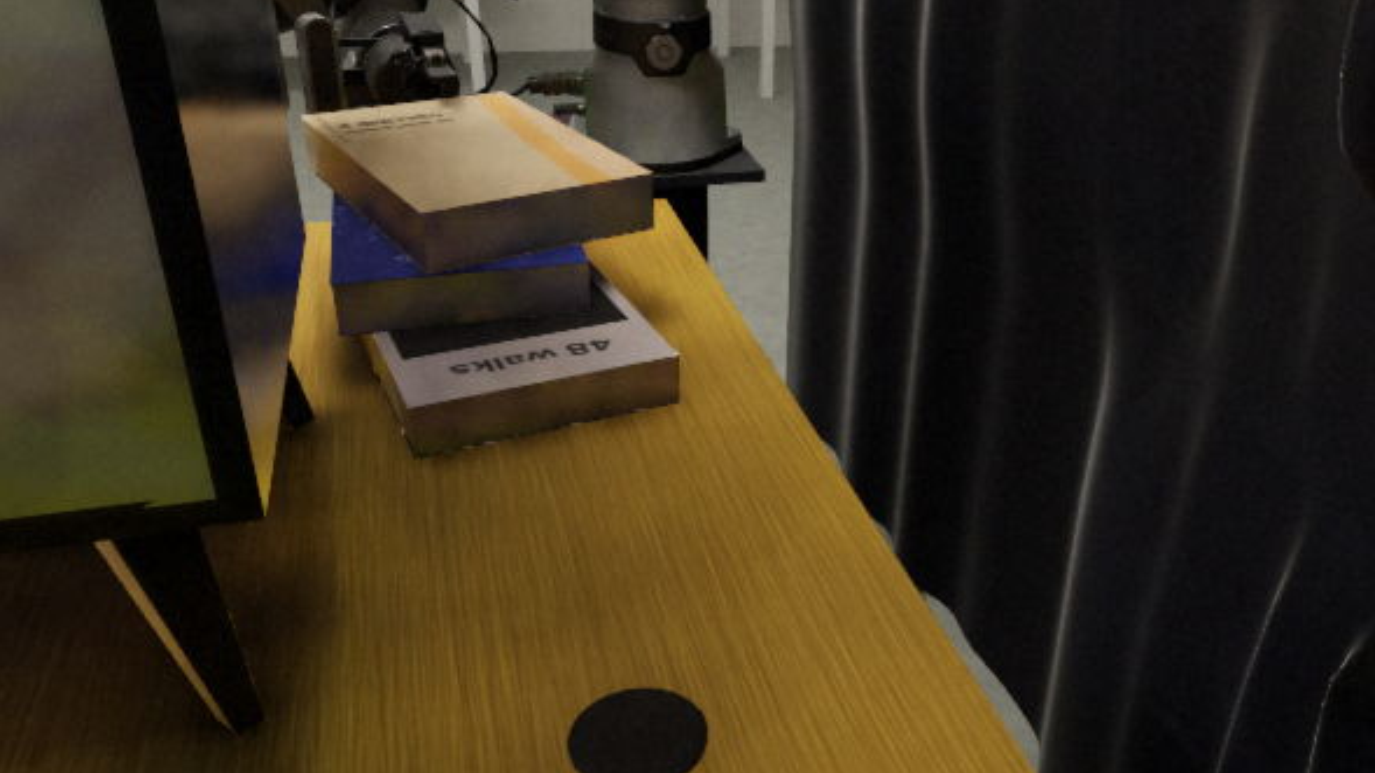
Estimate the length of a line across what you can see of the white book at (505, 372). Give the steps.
Real span: about 17.4 cm
Edges: (392, 406), (653, 328)
Span in the image = sqrt((653 - 392)^2 + (406 - 328)^2) = 272 px
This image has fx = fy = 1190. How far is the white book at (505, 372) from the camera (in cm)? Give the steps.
Distance from the camera = focal length * real span / span in the image = 1190 * 17.4 / 272 = 76.1 cm
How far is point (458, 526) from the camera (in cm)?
66.0
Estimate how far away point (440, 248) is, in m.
0.783
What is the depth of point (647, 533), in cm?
66.3
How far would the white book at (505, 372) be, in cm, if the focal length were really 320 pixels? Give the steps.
Distance from the camera = focal length * real span / span in the image = 320 * 17.4 / 272 = 20.5 cm
